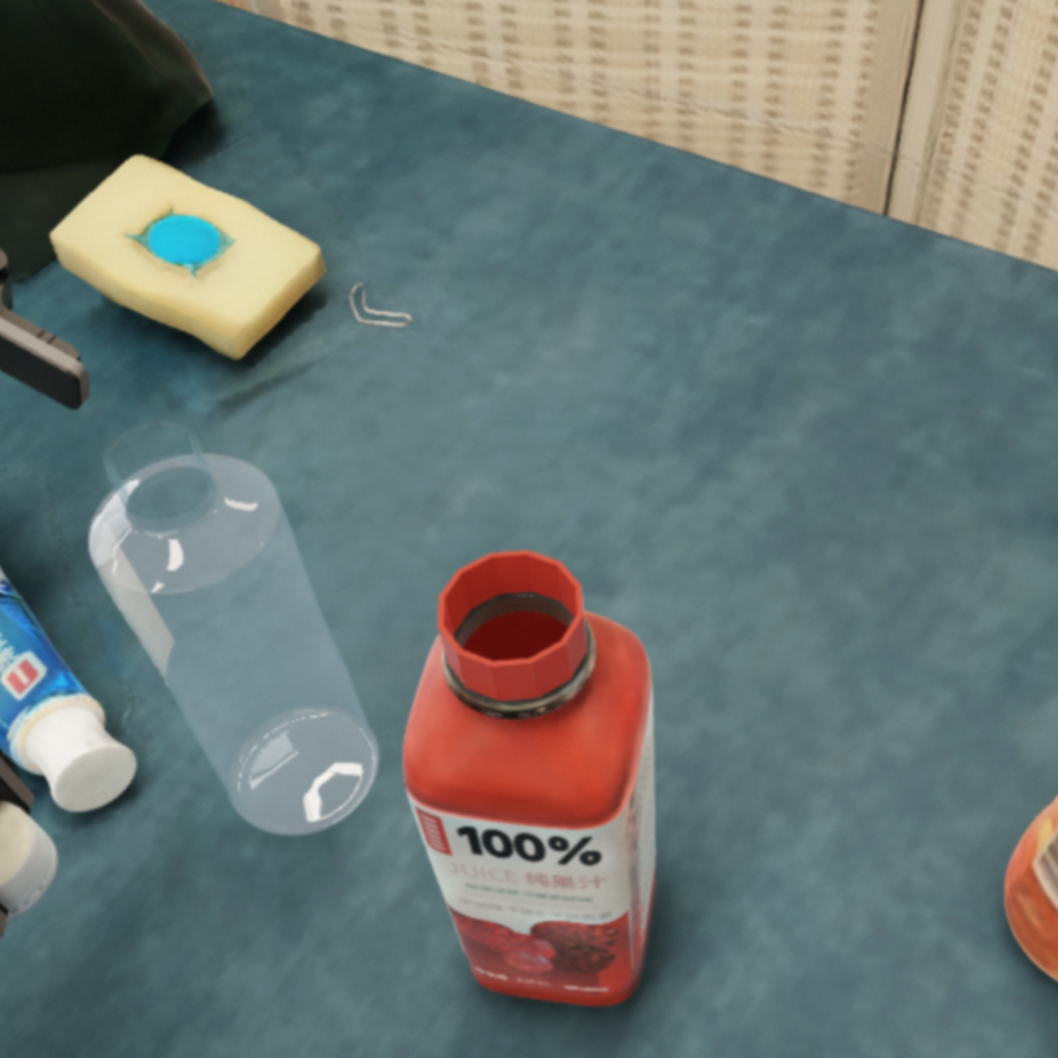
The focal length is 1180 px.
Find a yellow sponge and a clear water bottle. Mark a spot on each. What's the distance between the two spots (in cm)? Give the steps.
Yellow sponge: at (251, 263), depth ≈ 60.1 cm
Clear water bottle: at (220, 599), depth ≈ 33.6 cm
Gap across the image ≈ 20.1 cm
Depth gap = 60.1 − 33.6 = 26.5 cm
Straight-line distance = √(gap across the image² + depth gap²) = √(20.1² + 26.5²) = 33.3 cm
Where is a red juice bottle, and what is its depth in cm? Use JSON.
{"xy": [556, 925], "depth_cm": 34.9}
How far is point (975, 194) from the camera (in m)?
0.847
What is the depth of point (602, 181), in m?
0.692
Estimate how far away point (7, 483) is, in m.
0.558
